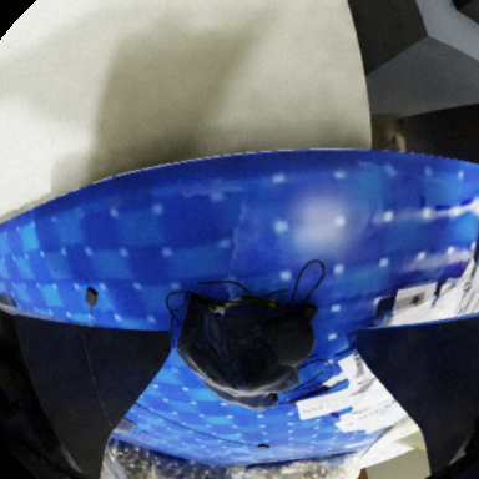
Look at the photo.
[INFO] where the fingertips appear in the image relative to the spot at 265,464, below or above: above
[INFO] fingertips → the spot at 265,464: 0.27 metres
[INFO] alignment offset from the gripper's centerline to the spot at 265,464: right: 0.01 metres; down: 0.25 metres
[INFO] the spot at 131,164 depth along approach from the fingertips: 0.01 metres
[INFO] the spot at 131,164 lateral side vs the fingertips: left
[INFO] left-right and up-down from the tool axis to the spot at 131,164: left: 0.07 metres; up: 0.09 metres
